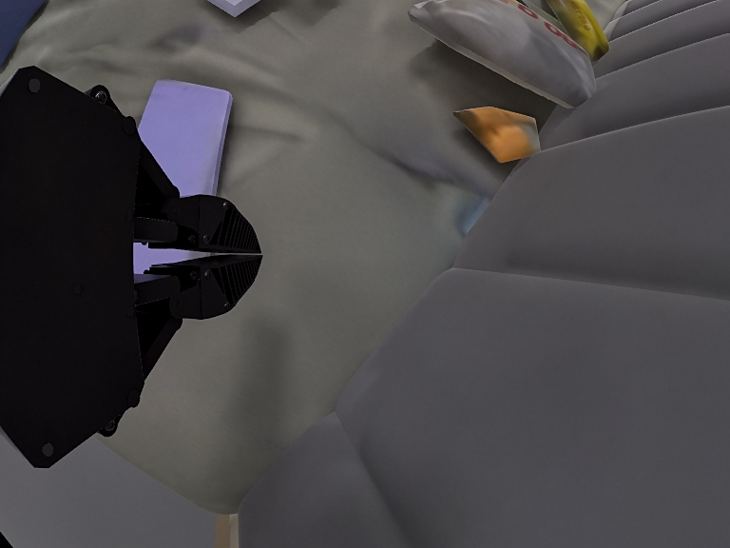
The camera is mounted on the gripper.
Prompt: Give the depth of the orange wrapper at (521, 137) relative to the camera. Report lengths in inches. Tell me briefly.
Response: The distance from the camera to the orange wrapper at (521, 137) is 10.5 inches.

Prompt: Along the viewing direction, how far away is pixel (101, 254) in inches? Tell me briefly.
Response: In camera coordinates, pixel (101, 254) has a depth of 2.3 inches.

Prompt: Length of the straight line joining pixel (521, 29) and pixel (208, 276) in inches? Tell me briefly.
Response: Measured point to point, pixel (521, 29) and pixel (208, 276) are 12.2 inches apart.

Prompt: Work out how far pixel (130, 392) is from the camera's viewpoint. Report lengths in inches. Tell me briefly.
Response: In this image, the depth of pixel (130, 392) is roughly 2.6 inches.

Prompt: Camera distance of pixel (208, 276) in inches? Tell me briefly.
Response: Looking through the camera, pixel (208, 276) is about 4.9 inches away.

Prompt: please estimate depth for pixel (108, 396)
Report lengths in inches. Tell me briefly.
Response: From the viewpoint of this photo, pixel (108, 396) is 2.3 inches away.

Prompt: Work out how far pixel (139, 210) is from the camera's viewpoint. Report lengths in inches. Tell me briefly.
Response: Pixel (139, 210) lies at roughly 4.0 inches from the camera.

